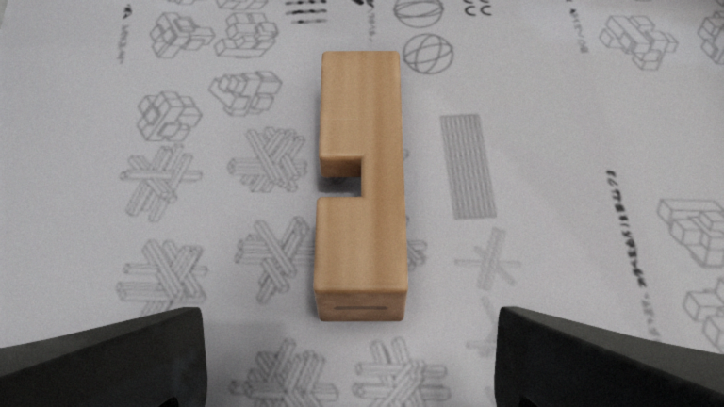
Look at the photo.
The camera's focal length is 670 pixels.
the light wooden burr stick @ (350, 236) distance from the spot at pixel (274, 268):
2.5 centimeters
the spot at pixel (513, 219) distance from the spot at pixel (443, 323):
3.1 centimeters
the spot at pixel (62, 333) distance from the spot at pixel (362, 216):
7.0 centimeters
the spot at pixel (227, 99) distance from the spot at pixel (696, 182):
11.9 centimeters
